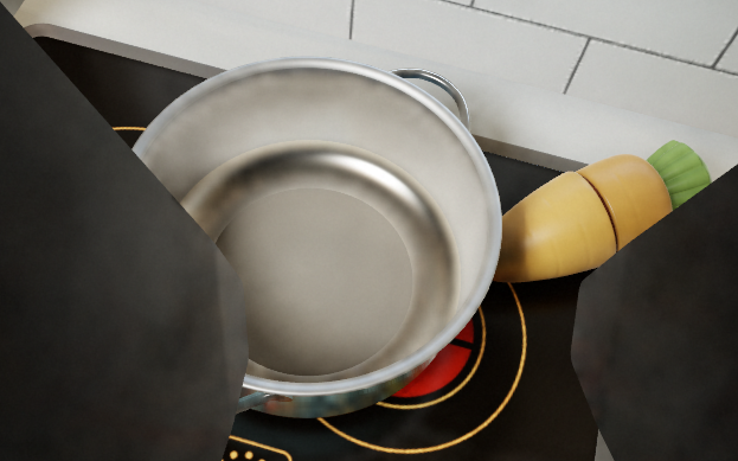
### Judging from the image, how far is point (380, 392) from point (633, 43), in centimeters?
about 17.4 centimeters

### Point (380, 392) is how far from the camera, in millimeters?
about 244 millimeters

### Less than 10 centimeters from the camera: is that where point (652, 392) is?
yes

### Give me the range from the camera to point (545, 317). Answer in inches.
about 11.3 inches

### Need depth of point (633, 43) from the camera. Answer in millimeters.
about 307 millimeters

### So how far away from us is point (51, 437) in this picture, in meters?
about 0.043 meters

